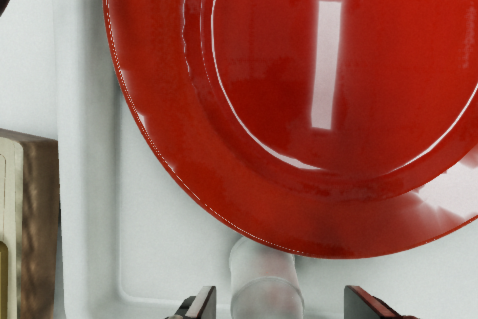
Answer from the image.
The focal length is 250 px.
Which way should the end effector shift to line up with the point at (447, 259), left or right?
right
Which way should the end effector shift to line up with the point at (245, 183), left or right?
left
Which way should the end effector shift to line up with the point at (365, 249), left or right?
right
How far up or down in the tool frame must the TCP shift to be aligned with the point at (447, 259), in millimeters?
11 mm up
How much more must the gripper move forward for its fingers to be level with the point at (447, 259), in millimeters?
49 mm
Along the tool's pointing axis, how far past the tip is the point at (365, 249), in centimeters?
1.8 cm
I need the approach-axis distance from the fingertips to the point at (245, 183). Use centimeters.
1.3 cm
